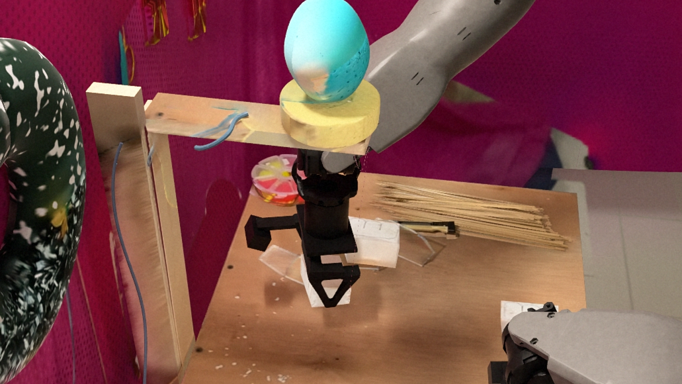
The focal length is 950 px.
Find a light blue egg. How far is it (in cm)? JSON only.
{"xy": [332, 73], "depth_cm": 91.1}
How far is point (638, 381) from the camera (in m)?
0.730
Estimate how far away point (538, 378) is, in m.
0.811
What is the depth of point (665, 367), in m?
0.730
